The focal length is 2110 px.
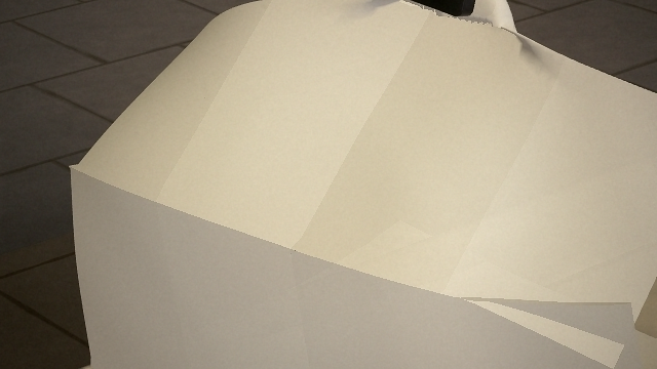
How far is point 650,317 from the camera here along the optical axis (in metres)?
0.680

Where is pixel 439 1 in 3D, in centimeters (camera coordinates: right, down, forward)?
(2.9, -4.8, 55.0)

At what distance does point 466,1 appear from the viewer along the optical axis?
0.545m

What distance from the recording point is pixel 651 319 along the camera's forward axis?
2.228ft

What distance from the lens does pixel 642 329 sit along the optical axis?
673 millimetres

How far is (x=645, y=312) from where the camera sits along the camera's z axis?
684 mm

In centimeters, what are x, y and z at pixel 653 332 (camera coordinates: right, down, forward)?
(10.3, 4.7, 67.1)

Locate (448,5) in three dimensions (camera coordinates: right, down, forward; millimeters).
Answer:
(31, -46, 548)

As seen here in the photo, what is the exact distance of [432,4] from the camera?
1.808 ft

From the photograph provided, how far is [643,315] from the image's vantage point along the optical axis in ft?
2.237

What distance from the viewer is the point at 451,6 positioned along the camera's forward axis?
547 mm

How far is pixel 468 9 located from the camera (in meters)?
0.547
